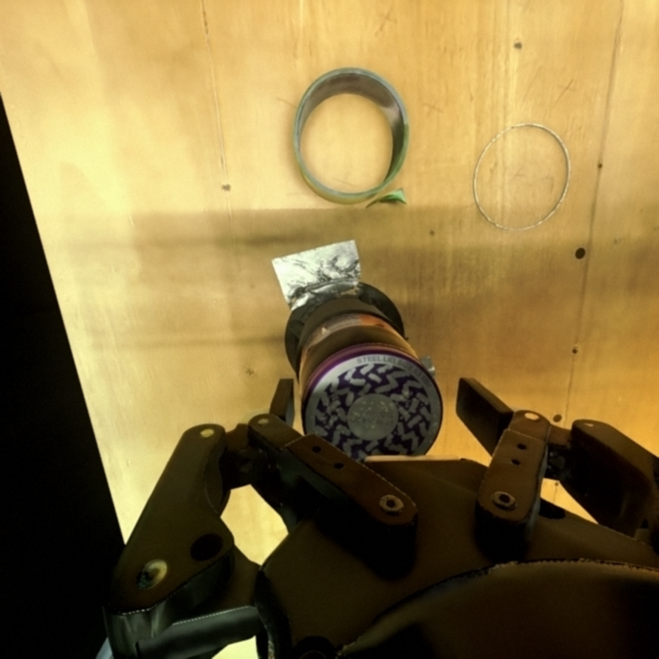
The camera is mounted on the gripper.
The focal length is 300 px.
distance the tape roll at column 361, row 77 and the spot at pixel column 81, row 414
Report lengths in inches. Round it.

In the real scene, the tape roll at column 361, row 77 and the spot at pixel column 81, row 414 are separated by 28 inches, point to point.

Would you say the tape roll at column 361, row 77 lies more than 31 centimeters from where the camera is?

No

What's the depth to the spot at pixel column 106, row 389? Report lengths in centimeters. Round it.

Seen from the camera, the spot at pixel column 106, row 389 lies at a depth of 27 centimeters.

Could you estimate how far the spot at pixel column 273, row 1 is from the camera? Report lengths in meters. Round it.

Relative to the camera, the spot at pixel column 273, row 1 sits at a depth of 0.21 meters.

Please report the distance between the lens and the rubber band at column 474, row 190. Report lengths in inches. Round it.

From the viewpoint of this photo, the rubber band at column 474, row 190 is 10 inches away.

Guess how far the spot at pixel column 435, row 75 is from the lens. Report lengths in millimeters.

The z-distance from the camera to the spot at pixel column 435, row 75 is 227 millimeters.

